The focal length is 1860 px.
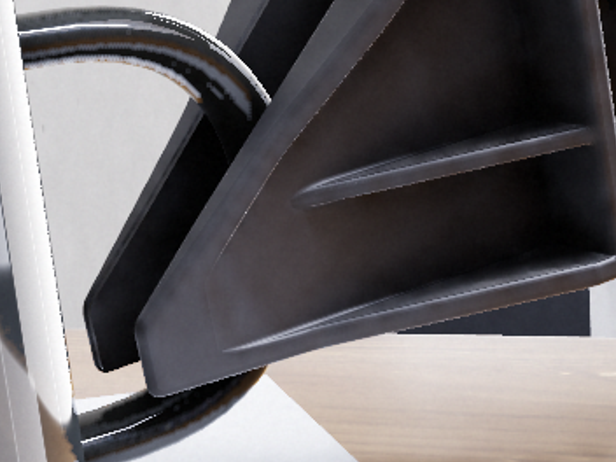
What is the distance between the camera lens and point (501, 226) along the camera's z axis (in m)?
0.308

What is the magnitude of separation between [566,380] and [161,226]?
153 mm

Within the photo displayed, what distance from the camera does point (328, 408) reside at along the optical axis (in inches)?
16.38

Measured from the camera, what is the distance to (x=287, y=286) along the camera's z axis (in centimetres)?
29.1

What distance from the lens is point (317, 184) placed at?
290mm

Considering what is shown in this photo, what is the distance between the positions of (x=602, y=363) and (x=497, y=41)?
15.5 centimetres

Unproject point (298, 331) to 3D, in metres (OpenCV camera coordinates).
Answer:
(-0.002, 0.016, 0.292)

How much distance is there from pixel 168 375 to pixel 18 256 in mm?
46

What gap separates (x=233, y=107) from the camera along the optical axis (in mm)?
290

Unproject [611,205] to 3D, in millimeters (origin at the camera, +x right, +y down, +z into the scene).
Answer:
(48, -4, 297)

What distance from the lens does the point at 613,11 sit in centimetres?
30.2

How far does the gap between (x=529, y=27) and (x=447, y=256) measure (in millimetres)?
39

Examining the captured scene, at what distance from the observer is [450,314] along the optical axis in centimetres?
29.5

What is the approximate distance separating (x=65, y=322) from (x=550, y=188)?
1.311 m

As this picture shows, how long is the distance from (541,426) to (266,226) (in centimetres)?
12.7

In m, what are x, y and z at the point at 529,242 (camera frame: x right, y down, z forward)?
(0.037, 0.002, 0.311)

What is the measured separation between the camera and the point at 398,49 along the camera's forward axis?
11.57 inches

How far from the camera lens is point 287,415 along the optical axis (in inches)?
15.85
